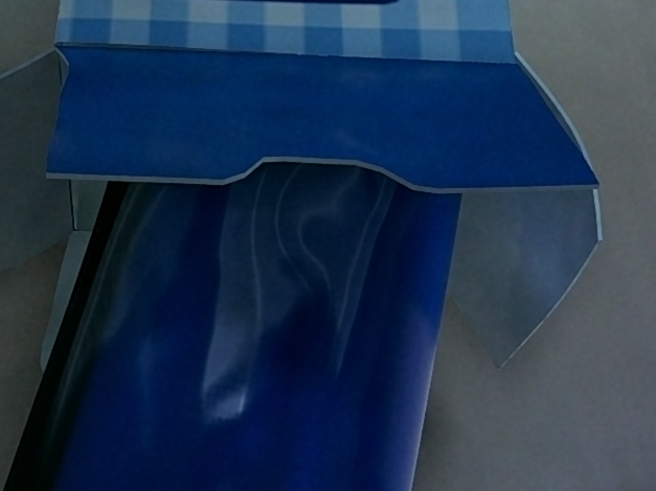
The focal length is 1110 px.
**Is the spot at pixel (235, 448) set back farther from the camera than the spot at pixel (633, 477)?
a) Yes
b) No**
b

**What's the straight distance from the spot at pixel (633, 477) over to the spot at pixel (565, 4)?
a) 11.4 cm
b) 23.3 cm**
a

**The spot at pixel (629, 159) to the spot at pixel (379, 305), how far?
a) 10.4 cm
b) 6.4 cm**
a

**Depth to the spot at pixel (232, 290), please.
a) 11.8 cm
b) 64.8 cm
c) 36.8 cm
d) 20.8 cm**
a

